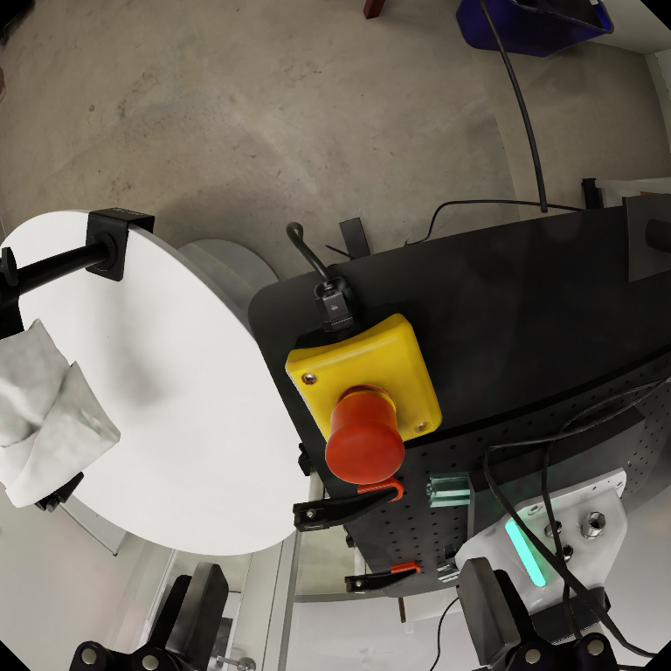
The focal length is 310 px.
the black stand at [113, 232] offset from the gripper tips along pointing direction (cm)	27
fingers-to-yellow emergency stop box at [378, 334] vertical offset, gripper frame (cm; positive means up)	+6
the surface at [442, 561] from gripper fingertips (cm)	38
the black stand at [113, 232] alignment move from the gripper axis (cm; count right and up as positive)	-29, +15
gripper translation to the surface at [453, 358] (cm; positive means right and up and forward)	+9, +3, +14
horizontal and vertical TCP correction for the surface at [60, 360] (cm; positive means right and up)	-29, +2
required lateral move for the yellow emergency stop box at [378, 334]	right
